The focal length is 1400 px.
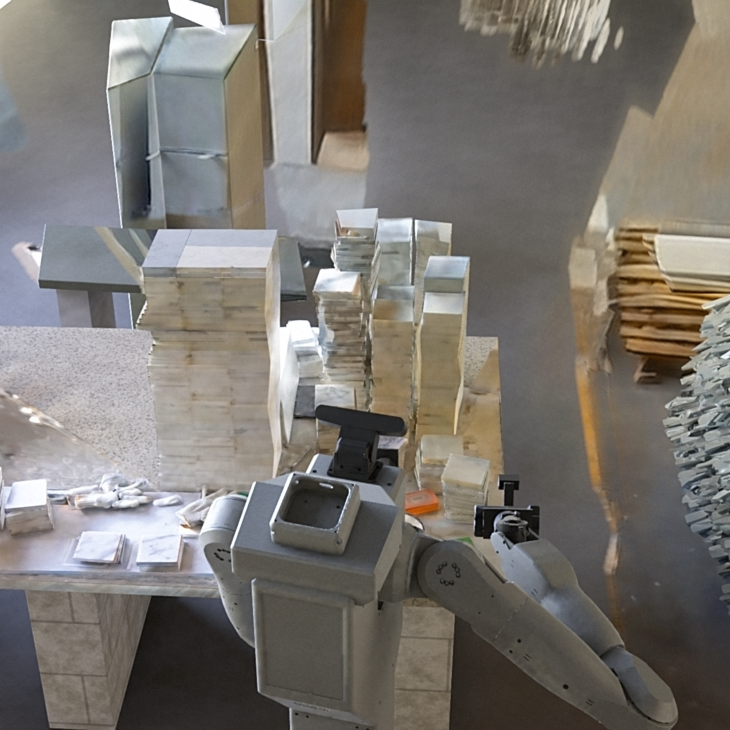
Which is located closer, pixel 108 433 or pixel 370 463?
pixel 370 463

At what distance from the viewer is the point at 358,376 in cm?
368.2

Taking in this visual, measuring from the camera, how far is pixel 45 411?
3925 millimetres

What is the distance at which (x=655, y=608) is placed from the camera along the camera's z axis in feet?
14.538

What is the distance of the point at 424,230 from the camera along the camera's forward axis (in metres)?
3.768

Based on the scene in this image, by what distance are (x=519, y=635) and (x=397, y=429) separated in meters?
0.439

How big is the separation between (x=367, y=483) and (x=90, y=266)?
2431mm

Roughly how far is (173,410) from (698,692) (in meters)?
1.814

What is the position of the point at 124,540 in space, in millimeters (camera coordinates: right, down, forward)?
(-593, 433, 3446)

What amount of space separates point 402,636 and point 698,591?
4.045 feet

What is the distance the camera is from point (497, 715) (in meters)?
4.064

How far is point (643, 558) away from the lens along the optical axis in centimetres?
463.0

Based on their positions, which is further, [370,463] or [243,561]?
[370,463]

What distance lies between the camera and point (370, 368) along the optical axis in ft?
12.410

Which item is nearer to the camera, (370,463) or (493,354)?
(370,463)

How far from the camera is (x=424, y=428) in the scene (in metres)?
3.764

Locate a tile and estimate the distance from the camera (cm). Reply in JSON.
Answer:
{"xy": [436, 449], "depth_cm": 358.5}

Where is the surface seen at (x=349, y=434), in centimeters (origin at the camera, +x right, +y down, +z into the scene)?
(-3.0, 13.1, 264.0)
